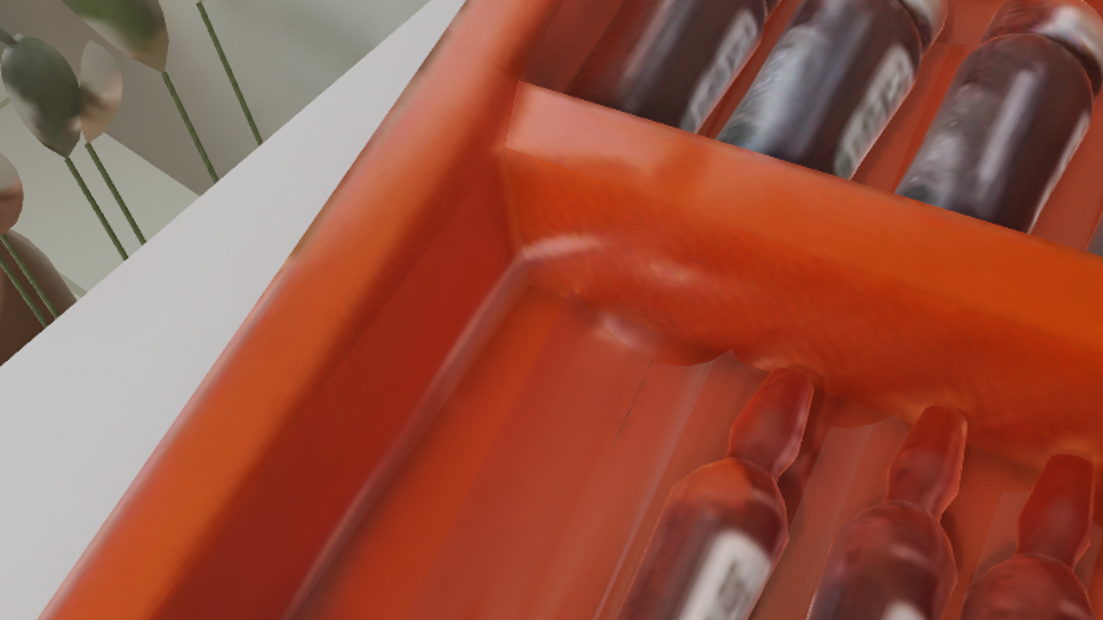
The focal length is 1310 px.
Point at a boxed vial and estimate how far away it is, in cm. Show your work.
Position in the image: (1009, 176)
Edges: (952, 78), (1079, 143)
Span in pixels = sqrt((1079 - 952)**2 + (143 - 78)**2) = 143 px
True span ~ 2.2 cm
Depth = focal length * true span / span in pixels = 1310 * 2.2 / 143 = 20.2 cm
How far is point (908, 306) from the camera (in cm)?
17.1
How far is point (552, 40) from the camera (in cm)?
19.7
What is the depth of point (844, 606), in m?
0.163
